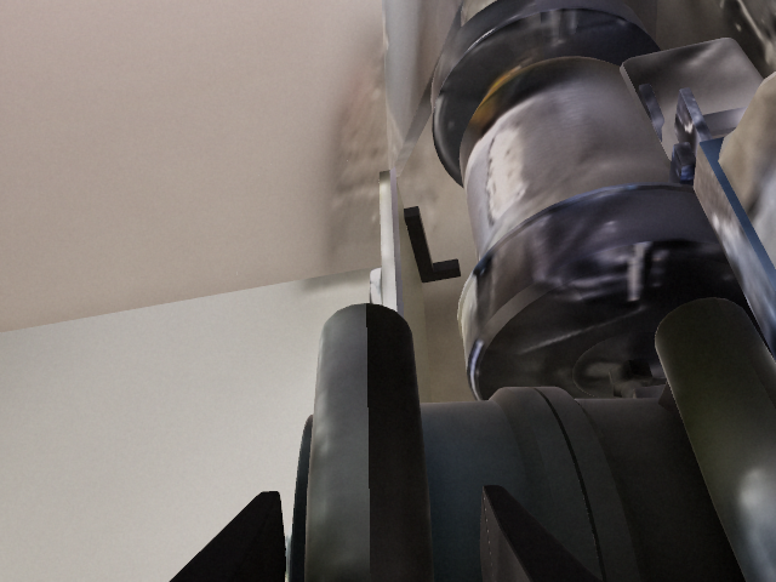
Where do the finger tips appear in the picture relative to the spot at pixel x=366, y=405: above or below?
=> Below.
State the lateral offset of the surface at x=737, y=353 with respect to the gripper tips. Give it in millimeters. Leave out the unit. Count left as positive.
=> -67
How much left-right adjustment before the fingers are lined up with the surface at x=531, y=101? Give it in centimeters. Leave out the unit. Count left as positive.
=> -9.7
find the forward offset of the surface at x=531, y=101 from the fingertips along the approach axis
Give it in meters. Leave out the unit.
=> 0.384
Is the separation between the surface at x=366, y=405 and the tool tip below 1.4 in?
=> Yes.
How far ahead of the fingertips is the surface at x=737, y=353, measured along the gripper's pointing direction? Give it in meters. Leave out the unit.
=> 0.029
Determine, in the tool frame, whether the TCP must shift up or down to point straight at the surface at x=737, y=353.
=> up
